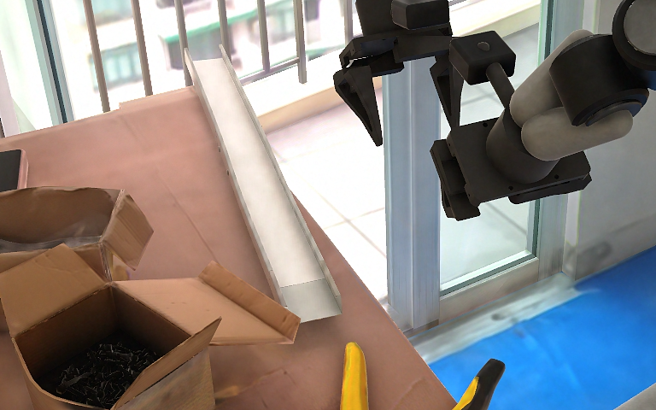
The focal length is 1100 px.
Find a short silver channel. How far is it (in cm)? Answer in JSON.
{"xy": [316, 295], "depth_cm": 95.1}
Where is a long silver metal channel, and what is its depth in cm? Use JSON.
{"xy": [240, 141], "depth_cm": 122.3}
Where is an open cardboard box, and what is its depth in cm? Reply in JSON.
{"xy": [241, 318], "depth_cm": 87.9}
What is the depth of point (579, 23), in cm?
186.1
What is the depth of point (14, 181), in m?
1.149
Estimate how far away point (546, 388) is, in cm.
188.6
